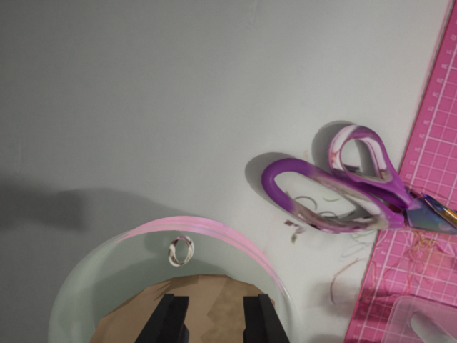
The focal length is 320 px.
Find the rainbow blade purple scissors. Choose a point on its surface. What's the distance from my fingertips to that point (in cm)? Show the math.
Where the fingertips would meet: at (216, 318), depth ≈ 15.7 cm
Rainbow blade purple scissors: at (391, 191), depth ≈ 22.4 cm
Ahead = object depth - fingertip depth = 22.4 - 15.7 = 6.7 cm
Right of the fingertips ≈ 11.9 cm
Down from the fingertips ≈ -5.7 cm
Distance = √(ahead² + right² + down²) = √(6.7² + 11.9² + (-5.7)²) = 14.8 cm
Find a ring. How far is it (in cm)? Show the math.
Location: (171, 259)
Opposite edges: (181, 235), (181, 265)
Apparent span = 265 - 235 = 30 px
Actual span ≈ 2.2 cm
Depth = focal length × actual span / apparent span = 320 × 2.2 / 30 = 23.5 cm
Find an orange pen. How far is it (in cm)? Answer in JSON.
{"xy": [445, 210], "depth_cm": 21.9}
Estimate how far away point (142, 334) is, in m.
0.124
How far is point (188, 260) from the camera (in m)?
0.235
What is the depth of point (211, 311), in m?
0.223
